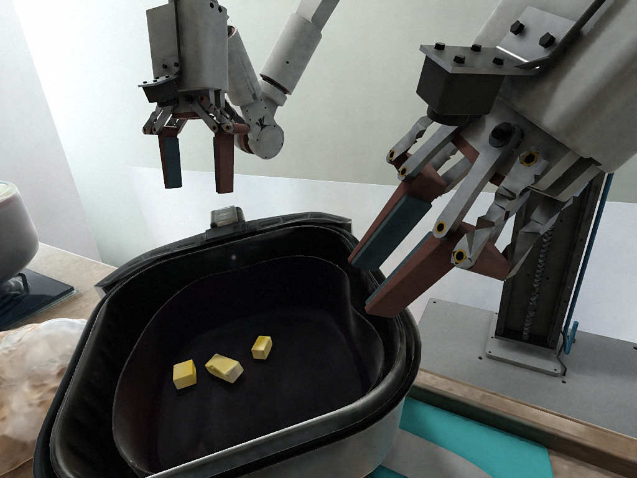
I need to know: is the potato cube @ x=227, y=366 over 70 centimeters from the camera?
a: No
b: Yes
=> a: No
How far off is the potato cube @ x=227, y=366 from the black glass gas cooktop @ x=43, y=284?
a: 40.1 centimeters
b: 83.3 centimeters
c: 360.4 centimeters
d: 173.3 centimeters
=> a: 40.1 centimeters
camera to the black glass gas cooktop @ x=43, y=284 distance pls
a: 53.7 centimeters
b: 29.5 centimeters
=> a: 53.7 centimeters
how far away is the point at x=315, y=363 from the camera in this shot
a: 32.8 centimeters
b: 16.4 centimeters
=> a: 32.8 centimeters
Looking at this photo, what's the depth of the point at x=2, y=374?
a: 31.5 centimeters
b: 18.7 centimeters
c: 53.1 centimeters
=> a: 31.5 centimeters
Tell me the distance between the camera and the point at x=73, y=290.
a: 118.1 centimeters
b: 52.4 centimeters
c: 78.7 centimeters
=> b: 52.4 centimeters
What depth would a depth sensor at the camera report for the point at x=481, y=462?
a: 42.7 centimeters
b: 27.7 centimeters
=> b: 27.7 centimeters
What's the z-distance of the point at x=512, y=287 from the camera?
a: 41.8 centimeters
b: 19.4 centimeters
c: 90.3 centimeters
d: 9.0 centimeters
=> c: 90.3 centimeters
